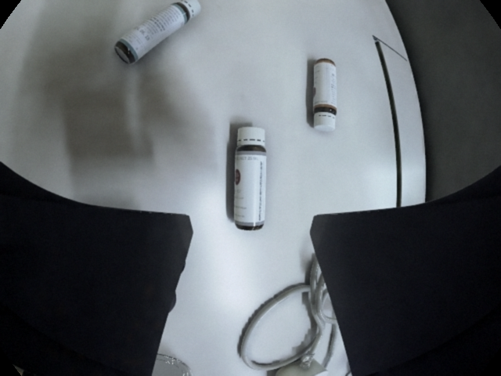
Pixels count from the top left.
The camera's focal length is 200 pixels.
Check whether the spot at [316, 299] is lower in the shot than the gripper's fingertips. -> yes
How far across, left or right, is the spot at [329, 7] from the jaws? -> right 11.6 centimeters
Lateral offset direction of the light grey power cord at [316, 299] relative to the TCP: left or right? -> right
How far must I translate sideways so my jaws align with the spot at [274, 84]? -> right 2.2 centimeters
